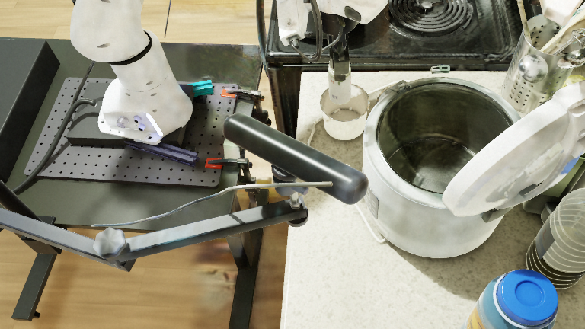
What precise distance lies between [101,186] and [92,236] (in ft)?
3.37

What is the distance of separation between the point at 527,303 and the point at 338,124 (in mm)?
549

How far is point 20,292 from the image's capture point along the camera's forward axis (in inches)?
79.10

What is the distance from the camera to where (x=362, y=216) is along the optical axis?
1038mm

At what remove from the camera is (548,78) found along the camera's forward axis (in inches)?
41.22

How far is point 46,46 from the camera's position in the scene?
134.5 centimetres

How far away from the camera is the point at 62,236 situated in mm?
639

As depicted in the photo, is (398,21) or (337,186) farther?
(398,21)

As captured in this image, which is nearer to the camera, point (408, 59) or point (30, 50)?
point (408, 59)

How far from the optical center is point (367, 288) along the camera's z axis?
963mm

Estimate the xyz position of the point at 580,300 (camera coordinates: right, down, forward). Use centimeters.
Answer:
(50.6, 23.9, 91.8)

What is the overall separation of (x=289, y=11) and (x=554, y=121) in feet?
1.55

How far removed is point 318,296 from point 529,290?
403mm

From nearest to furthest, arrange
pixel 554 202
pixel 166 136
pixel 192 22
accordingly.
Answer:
pixel 554 202 < pixel 166 136 < pixel 192 22

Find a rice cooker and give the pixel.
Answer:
(443, 218)

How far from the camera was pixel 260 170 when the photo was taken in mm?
2220

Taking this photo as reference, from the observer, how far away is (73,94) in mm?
1334

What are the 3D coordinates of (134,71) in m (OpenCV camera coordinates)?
(-0.315, -0.186, 1.040)

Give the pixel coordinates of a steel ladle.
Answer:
(528,66)
